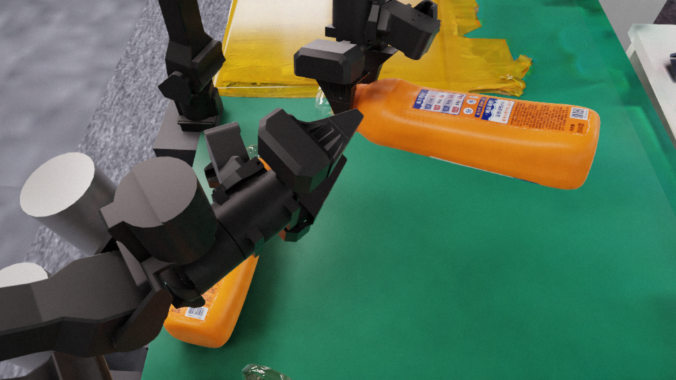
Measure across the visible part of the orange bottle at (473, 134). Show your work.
True size ≈ 8.0 cm
Edges: (468, 166), (480, 94)
Apparent size = √((480 - 468)² + (166 - 94)²) = 73 px
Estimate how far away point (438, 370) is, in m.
0.600
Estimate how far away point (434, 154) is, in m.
0.513
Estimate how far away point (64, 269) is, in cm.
36.3
